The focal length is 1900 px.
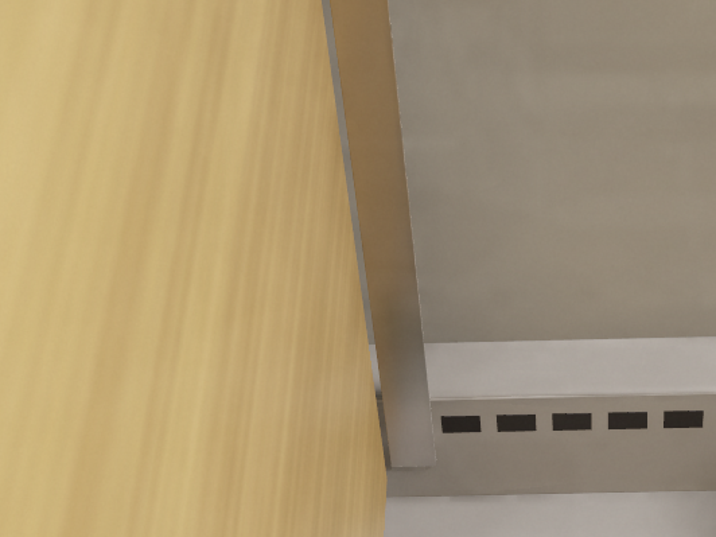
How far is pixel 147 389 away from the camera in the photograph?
381mm

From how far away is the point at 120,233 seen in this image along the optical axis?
362mm

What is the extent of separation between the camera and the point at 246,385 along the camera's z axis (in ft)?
1.64

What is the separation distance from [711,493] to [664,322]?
0.302 feet

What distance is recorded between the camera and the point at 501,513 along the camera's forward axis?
0.89 m

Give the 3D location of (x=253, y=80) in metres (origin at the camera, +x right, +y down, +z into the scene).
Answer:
(-0.029, -0.052, 0.527)

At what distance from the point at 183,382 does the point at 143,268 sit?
0.04m

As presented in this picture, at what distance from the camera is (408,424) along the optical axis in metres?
0.85

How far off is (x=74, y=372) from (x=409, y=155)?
1.534 ft

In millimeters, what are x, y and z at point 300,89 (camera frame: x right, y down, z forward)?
(-19, -58, 623)

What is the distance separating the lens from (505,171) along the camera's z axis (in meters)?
0.79

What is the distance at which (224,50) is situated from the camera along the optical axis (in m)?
0.48

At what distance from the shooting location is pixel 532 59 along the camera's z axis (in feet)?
2.44

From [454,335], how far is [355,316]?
0.339ft

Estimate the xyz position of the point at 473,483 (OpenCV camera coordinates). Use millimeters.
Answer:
(54, 101, 886)

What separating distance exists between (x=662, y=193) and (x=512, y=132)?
7.2 centimetres

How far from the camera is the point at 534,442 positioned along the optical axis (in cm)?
86.1
